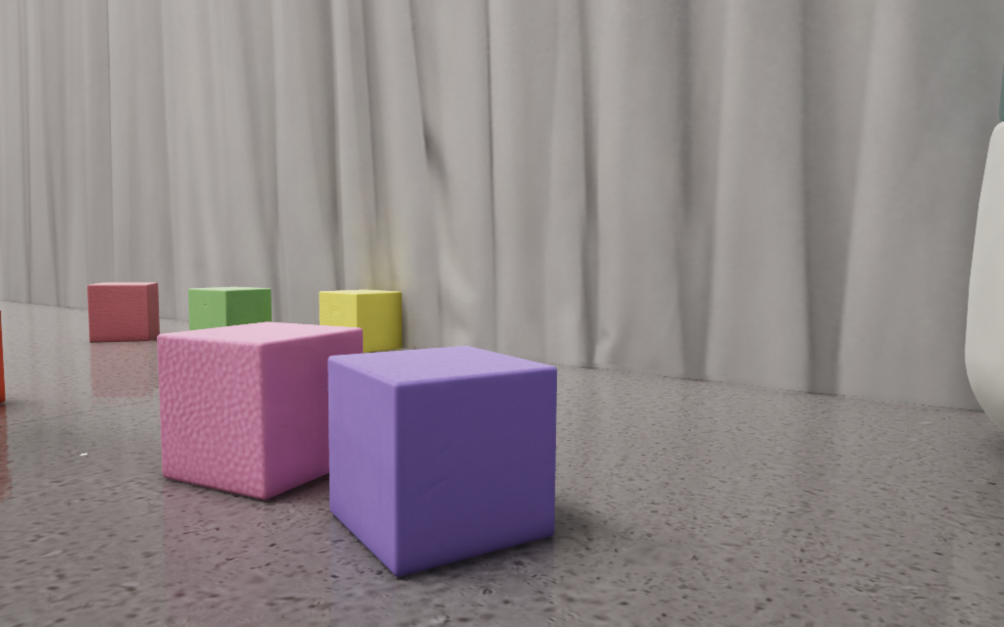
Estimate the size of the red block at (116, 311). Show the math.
Actual span: about 6.6 cm
Opposite edges: (88, 312), (158, 311)
Span in the image = sqrt((158 - 88)^2 + (312 - 311)^2) = 70 px
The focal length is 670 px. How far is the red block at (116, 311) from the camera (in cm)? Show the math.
Depth = focal length * actual span / span in the image = 670 * 6.6 / 70 = 63.2 cm
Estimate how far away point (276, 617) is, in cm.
15.7
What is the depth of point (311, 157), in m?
0.681
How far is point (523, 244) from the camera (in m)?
0.538
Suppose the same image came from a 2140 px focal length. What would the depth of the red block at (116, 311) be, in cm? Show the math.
Depth = focal length * actual span / span in the image = 2140 * 6.6 / 70 = 201.8 cm
